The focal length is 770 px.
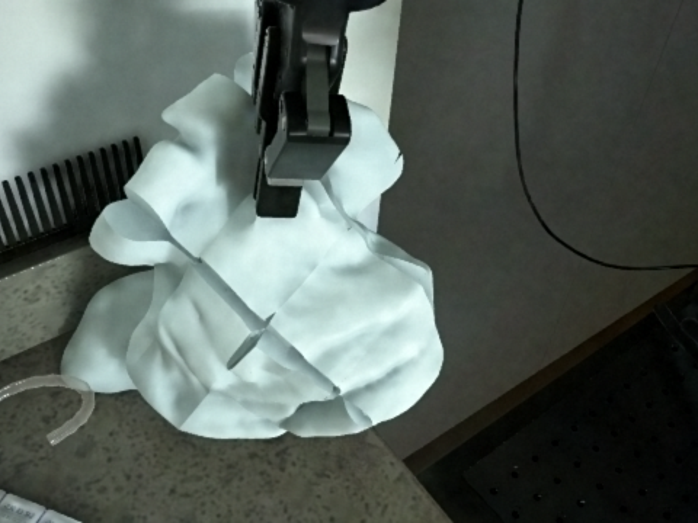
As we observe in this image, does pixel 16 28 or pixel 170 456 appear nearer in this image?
pixel 16 28

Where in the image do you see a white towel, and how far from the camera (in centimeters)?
(326, 355), 43.1 centimeters

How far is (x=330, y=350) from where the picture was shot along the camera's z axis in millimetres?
432

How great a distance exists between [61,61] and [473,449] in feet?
1.47

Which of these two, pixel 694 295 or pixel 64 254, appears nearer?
pixel 64 254

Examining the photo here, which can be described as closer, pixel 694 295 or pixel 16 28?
pixel 16 28

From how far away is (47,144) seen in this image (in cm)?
50.5

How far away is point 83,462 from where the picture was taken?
1.719ft

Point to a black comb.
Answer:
(67, 233)

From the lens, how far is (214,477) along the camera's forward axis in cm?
52.1

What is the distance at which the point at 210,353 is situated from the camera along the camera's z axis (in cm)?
44.0

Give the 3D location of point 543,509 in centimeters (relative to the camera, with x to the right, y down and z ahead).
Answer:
(15.8, 20.2, 62.0)

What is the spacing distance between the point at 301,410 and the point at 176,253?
0.12 meters

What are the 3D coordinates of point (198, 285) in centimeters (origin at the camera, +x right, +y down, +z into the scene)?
(-8.3, 1.3, 42.7)

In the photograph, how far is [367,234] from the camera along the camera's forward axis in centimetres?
45.3

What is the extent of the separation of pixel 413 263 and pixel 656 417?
359 millimetres

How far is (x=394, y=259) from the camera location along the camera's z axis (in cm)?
45.9

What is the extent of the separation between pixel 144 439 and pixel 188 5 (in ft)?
0.96

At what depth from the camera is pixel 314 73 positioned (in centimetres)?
31.4
